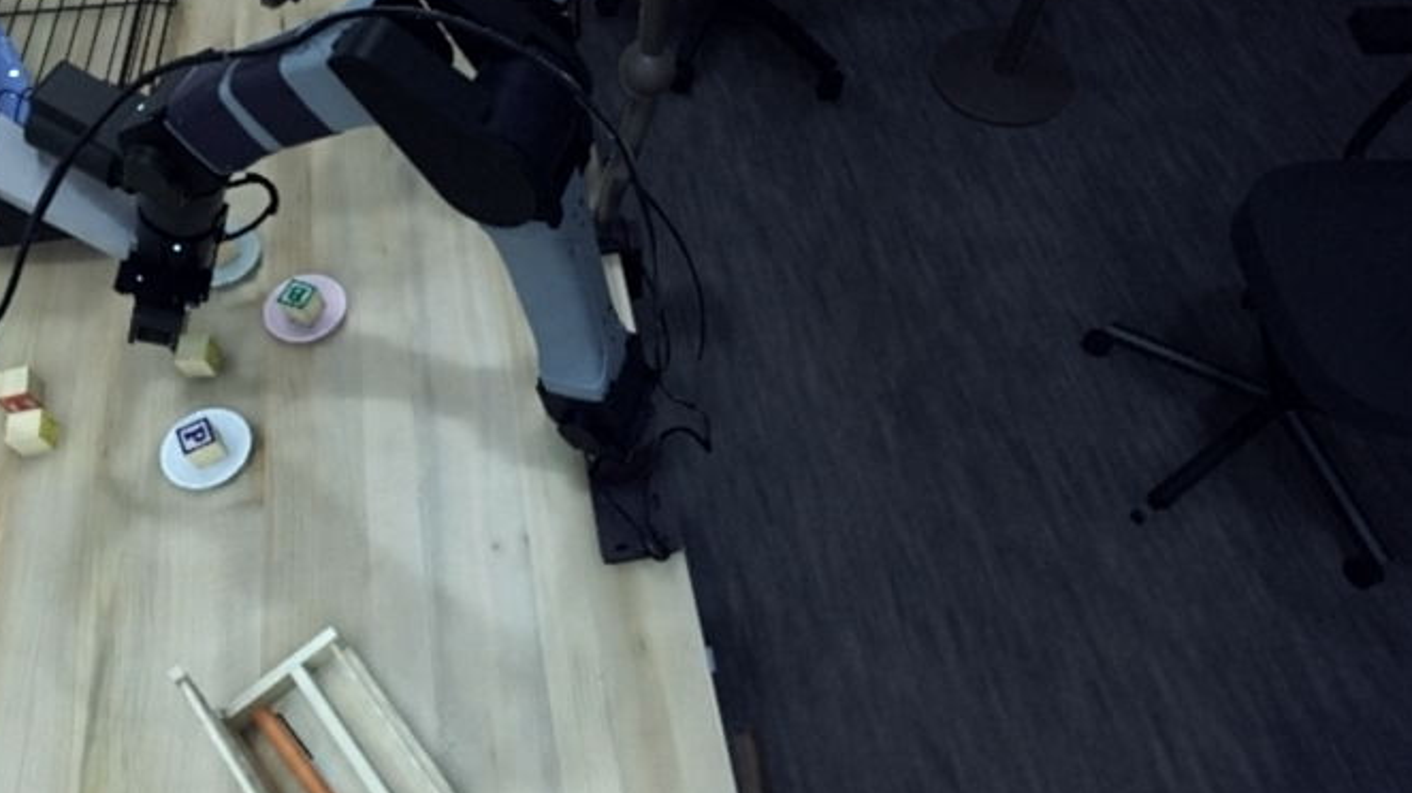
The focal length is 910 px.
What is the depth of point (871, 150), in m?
2.143
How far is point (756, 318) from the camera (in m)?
1.920
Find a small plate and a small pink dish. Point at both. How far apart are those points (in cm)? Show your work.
Small plate: at (231, 427), depth ≈ 84.1 cm
Small pink dish: at (291, 327), depth ≈ 89.7 cm
Offset in the image plane ≈ 10.3 cm
Depth offset = 89.7 - 84.1 = 5.6 cm
Total distance = √(offset in the image plane² + depth offset²) = √(10.3² + 5.6²) = 11.7 cm
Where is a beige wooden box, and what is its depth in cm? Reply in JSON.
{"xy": [335, 702], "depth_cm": 71.4}
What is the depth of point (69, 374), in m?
0.881
